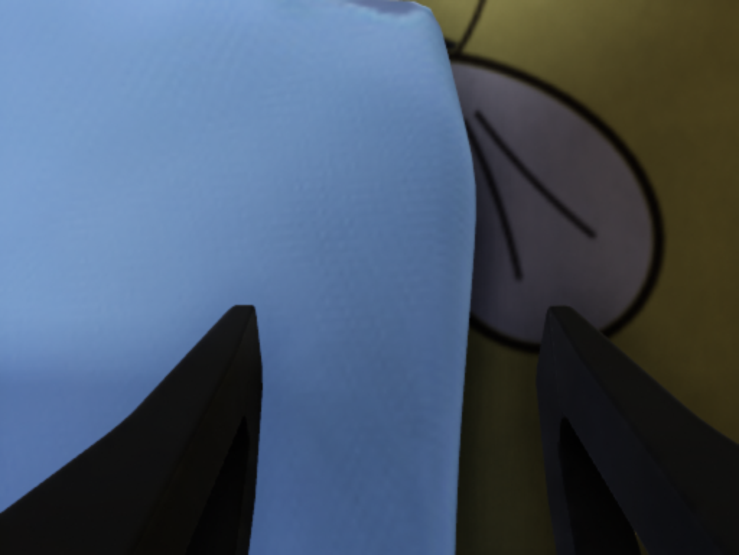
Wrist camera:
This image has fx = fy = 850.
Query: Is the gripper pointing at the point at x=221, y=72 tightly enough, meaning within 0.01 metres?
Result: no
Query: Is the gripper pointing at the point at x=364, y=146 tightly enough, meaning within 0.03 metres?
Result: yes
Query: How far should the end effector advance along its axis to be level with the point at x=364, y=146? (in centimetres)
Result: 3 centimetres
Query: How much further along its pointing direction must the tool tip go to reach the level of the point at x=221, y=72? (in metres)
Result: 0.04 metres
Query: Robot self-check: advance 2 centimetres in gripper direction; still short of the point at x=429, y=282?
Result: no
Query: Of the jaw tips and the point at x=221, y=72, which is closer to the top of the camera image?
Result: the point at x=221, y=72
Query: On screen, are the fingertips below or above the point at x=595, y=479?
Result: above
